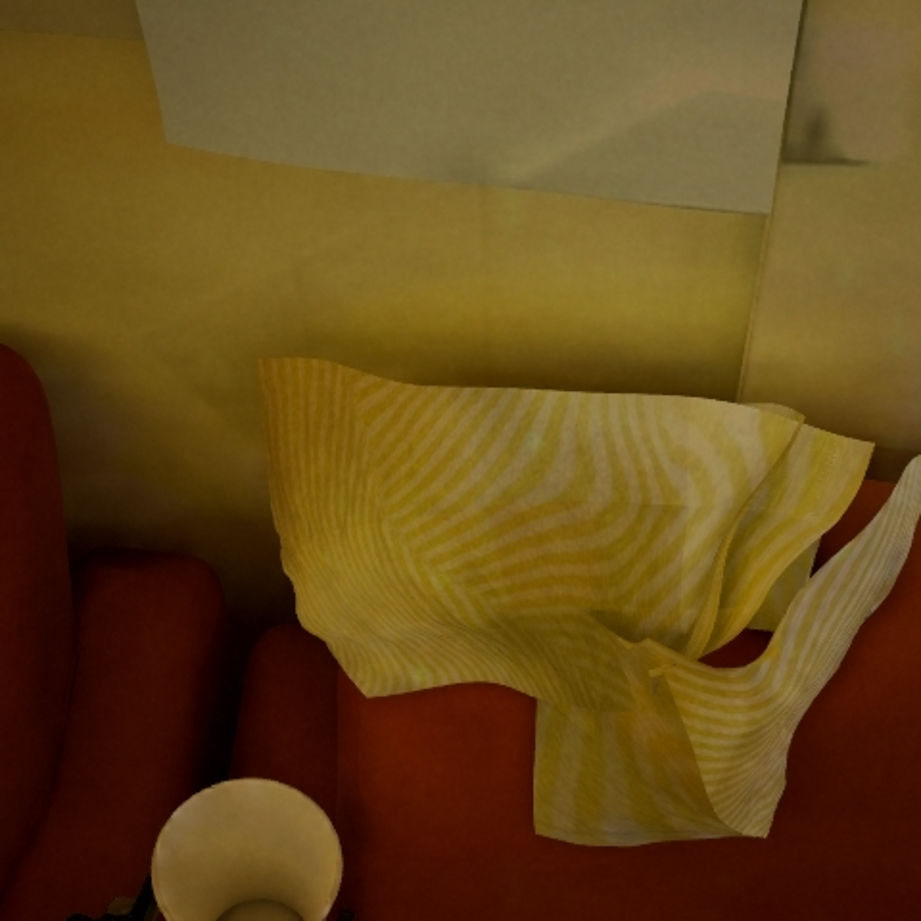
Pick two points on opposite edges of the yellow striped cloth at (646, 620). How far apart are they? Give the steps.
Physical span ≈ 24.9 cm
Edges: (293, 586), (851, 641)
Span in the image = √((851 - 293)² + (641 - 586)²) = 561 px
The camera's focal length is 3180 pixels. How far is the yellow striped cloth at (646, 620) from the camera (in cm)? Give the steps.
Distance from the camera = focal length · physical span / span in the image = 3180 · 24.9 / 561 = 141.1 cm
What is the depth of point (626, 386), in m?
1.475
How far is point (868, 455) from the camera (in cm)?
132.3
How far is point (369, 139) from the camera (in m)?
1.160
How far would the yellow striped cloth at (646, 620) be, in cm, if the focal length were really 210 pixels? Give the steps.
Distance from the camera = focal length · physical span / span in the image = 210 · 24.9 / 561 = 9.3 cm
